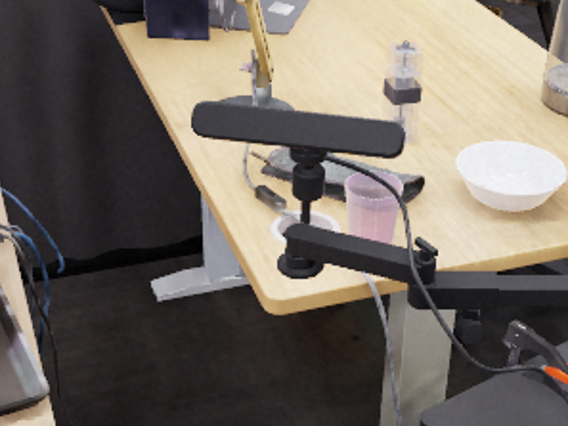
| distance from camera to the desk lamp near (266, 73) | 1.66 meters |
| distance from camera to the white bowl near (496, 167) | 1.50 meters |
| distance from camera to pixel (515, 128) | 1.65 meters |
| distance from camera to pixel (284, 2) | 2.12 meters |
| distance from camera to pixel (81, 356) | 2.38 meters |
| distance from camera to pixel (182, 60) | 1.87 meters |
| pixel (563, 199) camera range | 1.46 meters |
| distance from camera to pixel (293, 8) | 2.09 meters |
